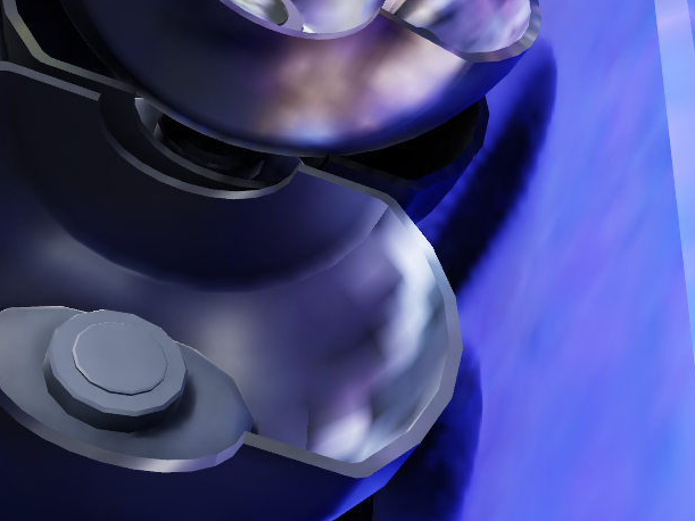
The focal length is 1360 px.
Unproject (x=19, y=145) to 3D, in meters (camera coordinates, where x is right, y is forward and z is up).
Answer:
(-0.049, 0.204, 0.017)

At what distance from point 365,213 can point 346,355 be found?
0.86 inches

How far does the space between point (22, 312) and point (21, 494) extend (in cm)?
3.9

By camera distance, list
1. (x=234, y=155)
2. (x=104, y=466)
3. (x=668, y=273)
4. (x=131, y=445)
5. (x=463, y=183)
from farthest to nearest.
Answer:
(x=463, y=183), (x=234, y=155), (x=131, y=445), (x=104, y=466), (x=668, y=273)

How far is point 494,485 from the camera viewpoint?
172mm

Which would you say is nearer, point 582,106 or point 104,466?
point 104,466

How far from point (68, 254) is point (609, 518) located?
0.109m

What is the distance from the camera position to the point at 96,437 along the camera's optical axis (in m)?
0.187

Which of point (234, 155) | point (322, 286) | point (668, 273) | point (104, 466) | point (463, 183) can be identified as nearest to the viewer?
point (668, 273)

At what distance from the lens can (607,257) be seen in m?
0.164

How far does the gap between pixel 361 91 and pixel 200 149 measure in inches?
1.86

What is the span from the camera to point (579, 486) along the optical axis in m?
0.144

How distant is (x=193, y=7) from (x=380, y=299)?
5.1 cm

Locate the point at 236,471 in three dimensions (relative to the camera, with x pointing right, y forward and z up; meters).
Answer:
(-0.013, 0.163, -0.025)

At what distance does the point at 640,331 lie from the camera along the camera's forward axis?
0.473 ft

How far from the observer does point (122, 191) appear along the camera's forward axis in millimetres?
208

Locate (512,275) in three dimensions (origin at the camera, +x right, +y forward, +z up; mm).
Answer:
(25, 203, -2)

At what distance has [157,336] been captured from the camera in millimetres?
199

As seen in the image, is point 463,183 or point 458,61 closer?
point 458,61

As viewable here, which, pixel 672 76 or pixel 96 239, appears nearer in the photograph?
pixel 672 76

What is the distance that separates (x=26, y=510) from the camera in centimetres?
17.0

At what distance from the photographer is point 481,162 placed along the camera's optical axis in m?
0.255

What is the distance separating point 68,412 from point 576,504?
3.02 inches
